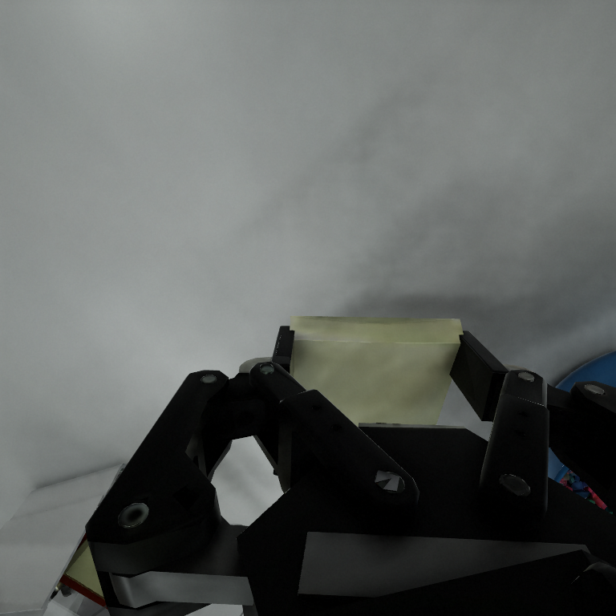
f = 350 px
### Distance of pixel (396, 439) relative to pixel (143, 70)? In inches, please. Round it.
8 in

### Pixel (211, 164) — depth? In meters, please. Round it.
Its depth is about 0.19 m.

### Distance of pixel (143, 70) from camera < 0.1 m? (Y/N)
N

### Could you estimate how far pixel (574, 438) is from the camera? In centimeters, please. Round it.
Its depth is about 11 cm.

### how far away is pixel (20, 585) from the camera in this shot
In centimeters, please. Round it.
25 cm or so.

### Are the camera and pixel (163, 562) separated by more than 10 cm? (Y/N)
N

